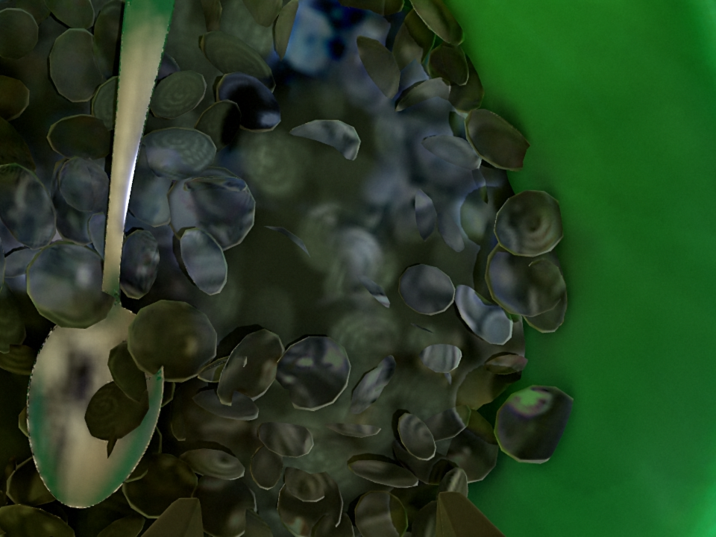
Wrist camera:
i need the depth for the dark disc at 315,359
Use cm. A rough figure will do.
Roughly 27cm
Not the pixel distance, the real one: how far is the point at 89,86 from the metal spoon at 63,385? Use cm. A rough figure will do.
Roughly 9cm
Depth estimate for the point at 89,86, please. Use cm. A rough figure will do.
Roughly 26cm
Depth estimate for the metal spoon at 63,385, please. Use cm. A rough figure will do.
Roughly 26cm
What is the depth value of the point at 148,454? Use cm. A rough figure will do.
Roughly 27cm
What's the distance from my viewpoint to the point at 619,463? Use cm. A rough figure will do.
Roughly 24cm
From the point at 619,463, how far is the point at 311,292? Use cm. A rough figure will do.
Roughly 10cm
